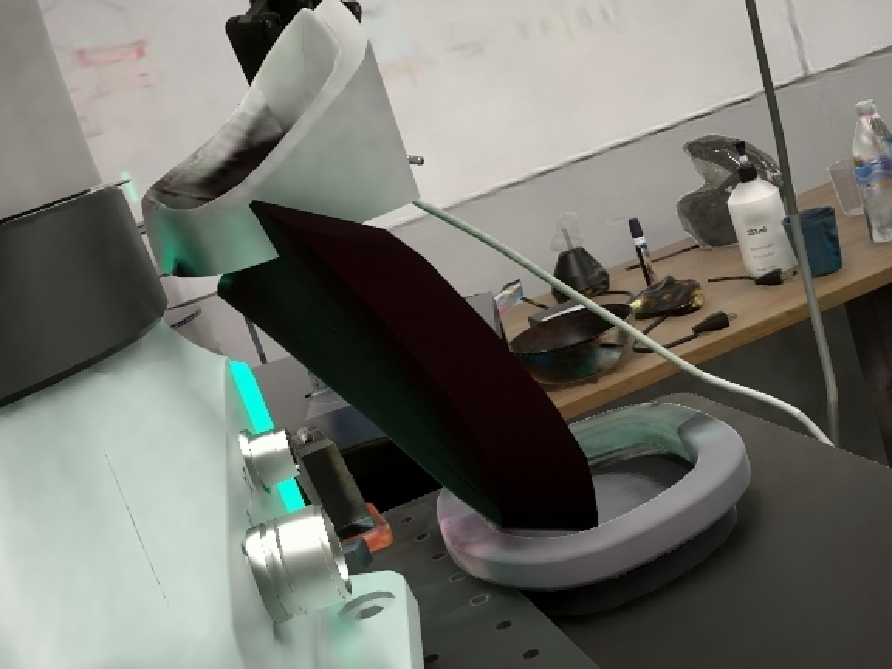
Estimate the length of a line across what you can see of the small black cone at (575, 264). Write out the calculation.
Real size ≈ 12.7 cm
Edge pixels: (556, 228), (593, 297)
Size in pixels = √((593 − 556)² + (297 − 228)²) = 78 px
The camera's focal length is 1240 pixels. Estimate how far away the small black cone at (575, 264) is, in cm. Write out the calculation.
Depth = focal length × real size ÷ size in pixels = 1240 × 12.7 ÷ 78 = 201.9 cm
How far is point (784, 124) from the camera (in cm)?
226.8
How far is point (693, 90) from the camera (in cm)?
220.2
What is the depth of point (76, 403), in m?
0.267
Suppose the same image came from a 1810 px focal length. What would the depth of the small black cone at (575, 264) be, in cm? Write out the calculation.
Depth = focal length × real size ÷ size in pixels = 1810 × 12.7 ÷ 78 = 294.7 cm
